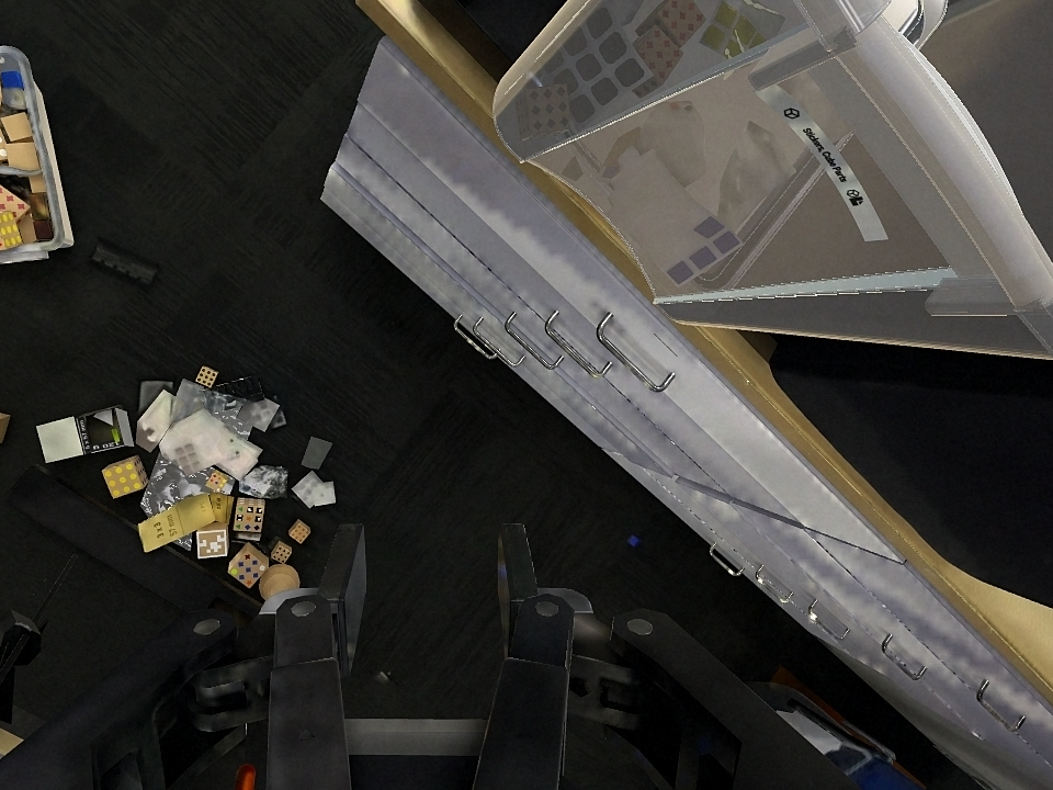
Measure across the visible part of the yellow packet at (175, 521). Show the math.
Real size: about 18.3 cm
Edge pixels: (139, 534), (233, 501)
Apparent size = sqrt((233 - 139)^2 + (534 - 501)^2) = 100 px
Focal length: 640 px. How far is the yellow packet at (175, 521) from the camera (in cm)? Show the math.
Depth = focal length * real size / apparent size = 640 * 18.3 / 100 = 117.1 cm
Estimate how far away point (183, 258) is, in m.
1.236
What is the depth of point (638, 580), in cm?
158.9
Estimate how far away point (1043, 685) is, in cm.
75.5
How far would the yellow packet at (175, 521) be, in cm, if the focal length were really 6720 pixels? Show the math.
Depth = focal length * real size / apparent size = 6720 * 18.3 / 100 = 1229.8 cm
